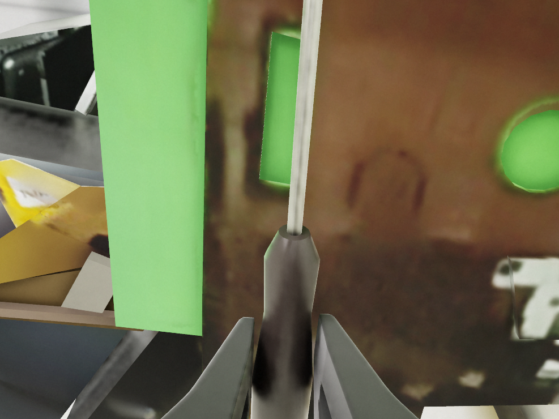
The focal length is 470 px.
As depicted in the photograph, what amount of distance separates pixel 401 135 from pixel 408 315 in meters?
0.059

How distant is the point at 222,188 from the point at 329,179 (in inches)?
1.10

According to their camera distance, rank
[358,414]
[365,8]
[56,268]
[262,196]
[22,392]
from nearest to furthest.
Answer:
[358,414]
[365,8]
[262,196]
[56,268]
[22,392]

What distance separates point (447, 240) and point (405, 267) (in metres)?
0.014

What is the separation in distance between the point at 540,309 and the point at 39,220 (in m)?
0.349

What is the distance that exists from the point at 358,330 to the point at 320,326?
52mm

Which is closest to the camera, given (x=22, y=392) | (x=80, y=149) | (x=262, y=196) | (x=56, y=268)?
(x=262, y=196)

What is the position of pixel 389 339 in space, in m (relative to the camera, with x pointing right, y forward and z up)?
(0.035, 0.149, -0.041)

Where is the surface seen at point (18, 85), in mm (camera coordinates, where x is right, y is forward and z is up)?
(-376, 680, 178)

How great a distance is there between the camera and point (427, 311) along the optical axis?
0.469 feet

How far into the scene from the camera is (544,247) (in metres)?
0.131

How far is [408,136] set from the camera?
0.378ft

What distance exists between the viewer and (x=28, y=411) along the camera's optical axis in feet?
1.783

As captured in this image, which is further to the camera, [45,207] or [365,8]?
[45,207]

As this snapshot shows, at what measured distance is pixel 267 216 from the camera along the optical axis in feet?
0.417

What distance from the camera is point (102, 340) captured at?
1.589ft

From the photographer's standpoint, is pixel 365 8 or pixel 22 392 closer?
pixel 365 8

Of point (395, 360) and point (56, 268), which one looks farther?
point (56, 268)

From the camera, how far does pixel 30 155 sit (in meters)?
0.411

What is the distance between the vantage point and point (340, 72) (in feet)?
0.353

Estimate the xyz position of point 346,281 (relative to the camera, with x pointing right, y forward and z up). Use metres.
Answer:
(0.020, 0.138, -0.021)

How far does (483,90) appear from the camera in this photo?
10.9cm
